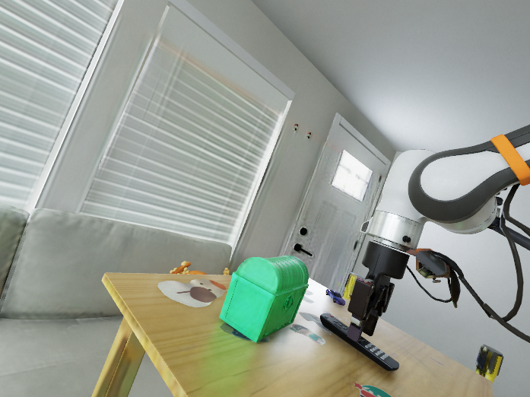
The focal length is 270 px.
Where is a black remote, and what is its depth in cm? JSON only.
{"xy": [373, 352], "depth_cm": 44.7}
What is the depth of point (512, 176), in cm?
31.8
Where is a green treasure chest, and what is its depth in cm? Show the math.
Location: (274, 296)
Endpoints: (246, 336), (280, 256)
Apparent size = √((280 - 246)² + (336 - 256)²) = 87 px
Actual size ≈ 12.7 cm
Distance from the camera = focal length × actual size / apparent size = 270 × 12.7 / 87 = 39.4 cm
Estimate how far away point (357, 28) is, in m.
1.478
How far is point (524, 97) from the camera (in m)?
1.521
